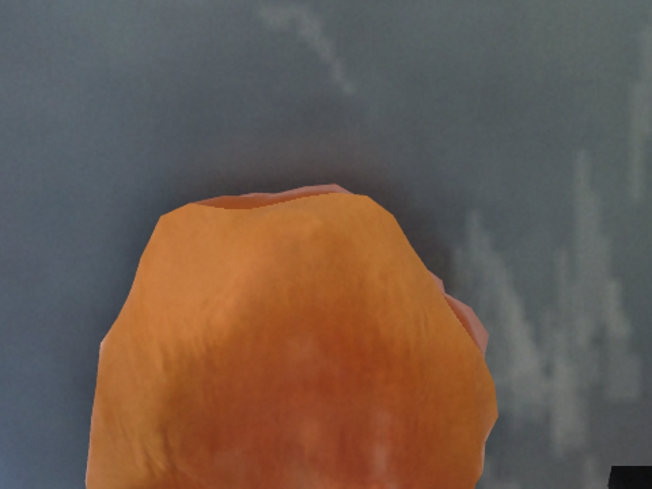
what is distance of the spot at [385, 470] to the camera
(Unit: mm) Use a full sentence.
The range from the camera to the spot at [385, 470] is 100 millimetres.
Please tell me the depth of the spot at [436, 319] as seen from the camera. (Unit: mm) Use a full sentence.
By my estimate, the spot at [436, 319] is 100 millimetres from the camera.
From this vantage point, how far off is the spot at [328, 484]? (Unit: mm) Use a full sentence.
The spot at [328, 484] sits 103 millimetres from the camera.
How far is the spot at [223, 368] from where the picture was taken? (Unit: mm) Use a full sentence.
The distance between the lens and the spot at [223, 368] is 92 millimetres.
How far off is the spot at [436, 319] from the spot at [328, 484]? (Unit: mm) Use a full sentence.
The spot at [436, 319] lies at a distance from the spot at [328, 484] of about 33 millimetres.
depth from camera for the spot at [156, 352]
(Unit: mm) Use a full sentence.
From where the picture was taken, the spot at [156, 352] is about 97 millimetres away.
